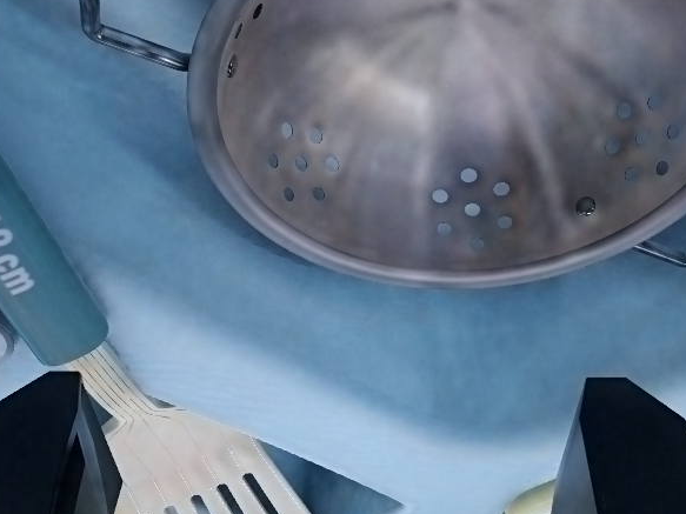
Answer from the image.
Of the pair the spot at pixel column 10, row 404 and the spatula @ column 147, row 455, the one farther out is the spatula @ column 147, row 455.
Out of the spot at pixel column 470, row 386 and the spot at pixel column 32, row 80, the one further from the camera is the spot at pixel column 470, row 386.
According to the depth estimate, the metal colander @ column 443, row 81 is 0.214 meters from the camera.
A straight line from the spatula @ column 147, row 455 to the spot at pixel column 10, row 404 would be 0.125 meters long.
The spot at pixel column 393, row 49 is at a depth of 0.208 meters.
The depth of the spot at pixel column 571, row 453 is 0.117 meters.
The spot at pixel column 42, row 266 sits 0.168 meters from the camera.
